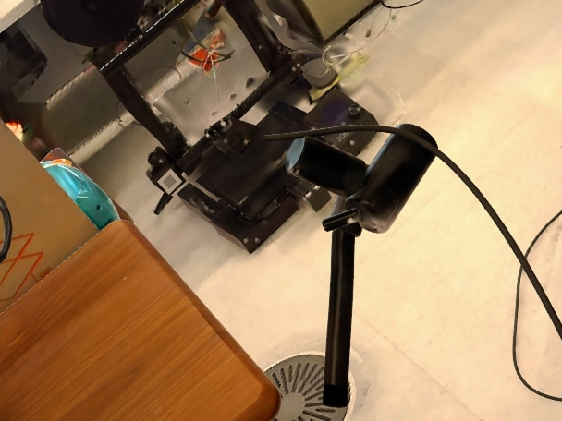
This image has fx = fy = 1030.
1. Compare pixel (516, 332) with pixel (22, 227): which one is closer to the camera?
pixel (22, 227)
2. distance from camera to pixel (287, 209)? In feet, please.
about 7.0 feet
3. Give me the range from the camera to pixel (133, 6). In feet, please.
about 6.1 feet
